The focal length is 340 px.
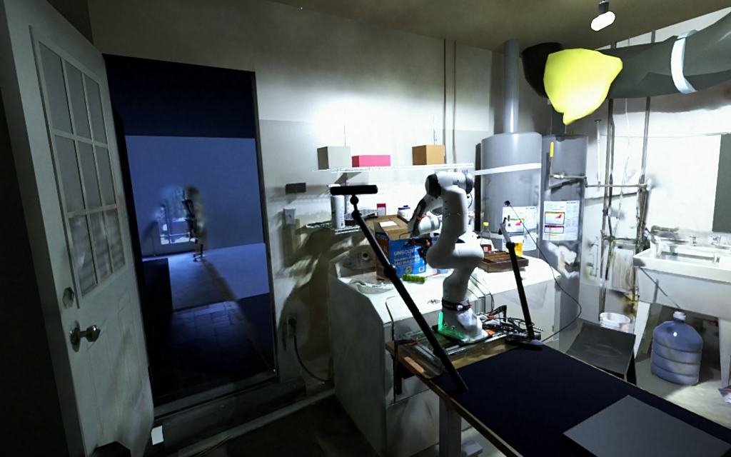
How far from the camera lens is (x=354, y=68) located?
238.0 cm

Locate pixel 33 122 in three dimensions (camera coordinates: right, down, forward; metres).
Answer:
(-1.019, -0.326, 1.036)

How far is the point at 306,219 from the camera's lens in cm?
232.4

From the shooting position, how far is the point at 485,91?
305.6 cm

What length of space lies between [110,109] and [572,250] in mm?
3565

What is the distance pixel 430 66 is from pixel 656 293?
2.388m

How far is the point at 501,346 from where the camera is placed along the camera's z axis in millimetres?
1462

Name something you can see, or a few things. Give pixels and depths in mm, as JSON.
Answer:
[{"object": "water jug", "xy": [672, 365], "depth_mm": 2350}, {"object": "clear plastic dustpan", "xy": [365, 290], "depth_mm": 1800}]

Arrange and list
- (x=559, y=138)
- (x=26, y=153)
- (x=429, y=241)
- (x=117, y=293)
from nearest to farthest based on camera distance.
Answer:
(x=26, y=153), (x=117, y=293), (x=429, y=241), (x=559, y=138)

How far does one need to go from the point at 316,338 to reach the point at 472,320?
1369mm

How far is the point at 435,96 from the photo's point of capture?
2774 mm

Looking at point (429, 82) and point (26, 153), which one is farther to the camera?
point (429, 82)

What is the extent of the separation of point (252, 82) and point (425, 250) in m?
1.502

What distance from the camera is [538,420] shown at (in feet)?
3.327

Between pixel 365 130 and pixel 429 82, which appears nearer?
pixel 365 130

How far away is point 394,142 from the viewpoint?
261.8cm

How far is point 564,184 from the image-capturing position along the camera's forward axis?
2.987 metres

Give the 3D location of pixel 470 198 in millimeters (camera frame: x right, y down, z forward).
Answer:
(963, -273, 3106)
